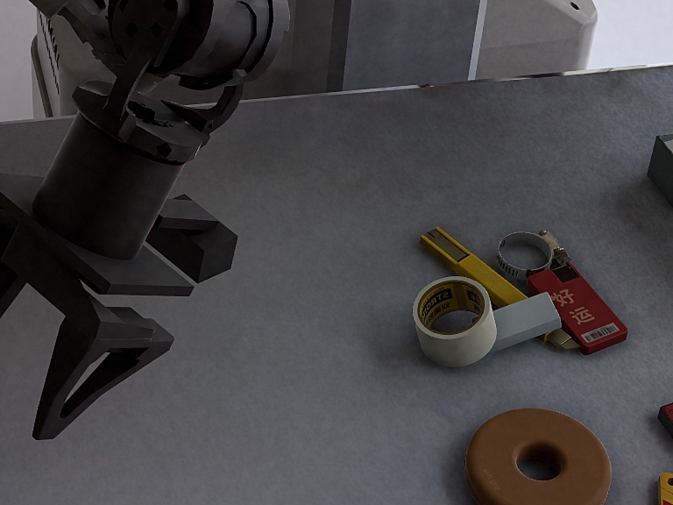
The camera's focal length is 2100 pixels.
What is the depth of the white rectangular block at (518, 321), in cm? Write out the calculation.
True span ≈ 2.5 cm
Opposite edges: (512, 304), (525, 340)
Apparent span = √((525 − 512)² + (340 − 304)²) = 38 px
Distance from the camera = focal length × true span / apparent span = 2100 × 2.5 / 38 = 138.2 cm
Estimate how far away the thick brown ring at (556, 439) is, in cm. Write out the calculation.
True span ≈ 8.6 cm
Opposite edges: (465, 456), (609, 456)
Apparent span = 609 − 465 = 144 px
Distance from the camera = focal length × true span / apparent span = 2100 × 8.6 / 144 = 125.4 cm
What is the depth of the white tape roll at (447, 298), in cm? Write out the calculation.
True span ≈ 5.6 cm
Opposite edges: (443, 277), (465, 365)
Apparent span = √((465 − 443)² + (365 − 277)²) = 91 px
Distance from the camera = focal length × true span / apparent span = 2100 × 5.6 / 91 = 129.2 cm
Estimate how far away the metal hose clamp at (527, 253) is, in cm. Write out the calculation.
True span ≈ 4.4 cm
Opposite edges: (497, 265), (558, 241)
Apparent span = √((558 − 497)² + (265 − 241)²) = 66 px
Distance from the camera = focal length × true span / apparent span = 2100 × 4.4 / 66 = 140.0 cm
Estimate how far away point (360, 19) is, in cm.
158.2
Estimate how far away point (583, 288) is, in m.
1.353
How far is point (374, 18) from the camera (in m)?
1.584
